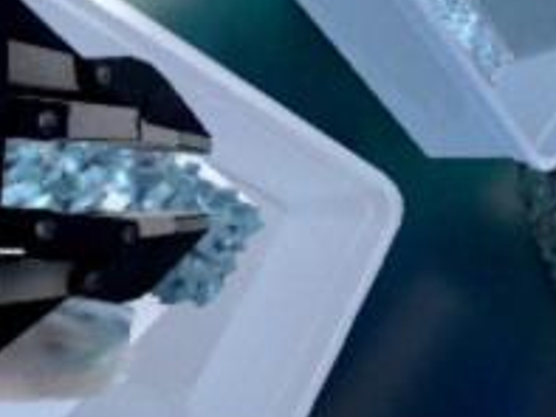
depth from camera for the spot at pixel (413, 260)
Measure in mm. 341 mm
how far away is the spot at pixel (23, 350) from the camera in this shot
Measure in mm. 194 mm
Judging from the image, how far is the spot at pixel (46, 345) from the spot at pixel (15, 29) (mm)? 131 mm
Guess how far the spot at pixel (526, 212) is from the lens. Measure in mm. 369 mm
